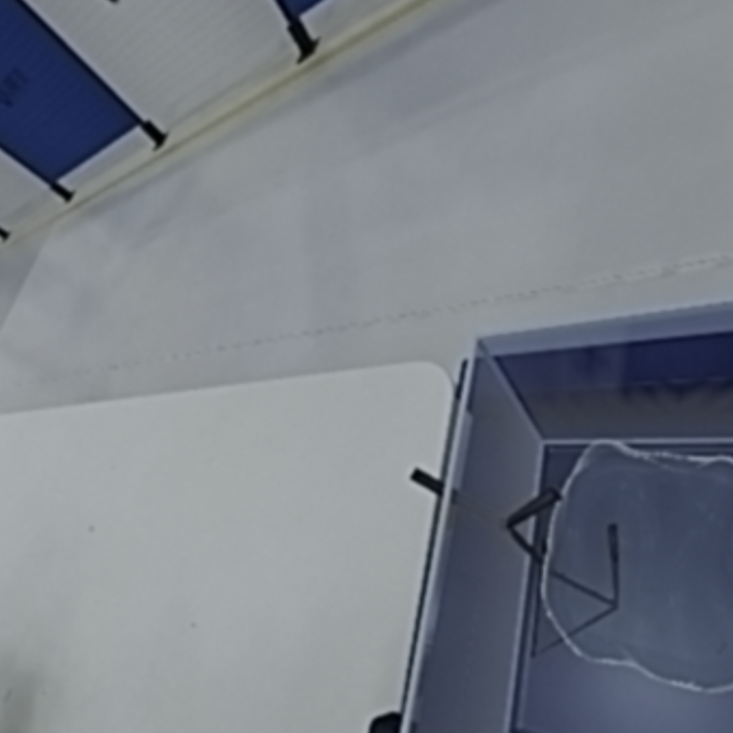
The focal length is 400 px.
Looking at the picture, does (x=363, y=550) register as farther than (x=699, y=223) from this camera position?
No

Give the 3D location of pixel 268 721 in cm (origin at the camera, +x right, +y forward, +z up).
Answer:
(-7.6, 25.7, -26.9)

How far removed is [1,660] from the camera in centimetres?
50.3

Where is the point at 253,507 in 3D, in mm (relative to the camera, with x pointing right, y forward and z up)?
(-104, 389, -142)

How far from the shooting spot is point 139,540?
0.466 m

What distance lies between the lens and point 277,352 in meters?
1.840

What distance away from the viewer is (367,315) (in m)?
1.620

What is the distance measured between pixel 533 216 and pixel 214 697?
1473 millimetres

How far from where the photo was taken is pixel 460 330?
1.316 metres

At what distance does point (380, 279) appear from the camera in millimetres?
1684

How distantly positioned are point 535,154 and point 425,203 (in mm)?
414

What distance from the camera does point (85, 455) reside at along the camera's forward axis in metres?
0.637

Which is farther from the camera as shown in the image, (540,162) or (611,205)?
(540,162)

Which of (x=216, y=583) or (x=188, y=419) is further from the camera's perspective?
(x=188, y=419)

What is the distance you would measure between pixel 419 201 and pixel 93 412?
4.695 feet

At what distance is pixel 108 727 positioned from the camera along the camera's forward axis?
34.5cm

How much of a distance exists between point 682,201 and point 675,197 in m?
0.025

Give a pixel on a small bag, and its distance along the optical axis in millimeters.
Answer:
(693, 634), 54 millimeters
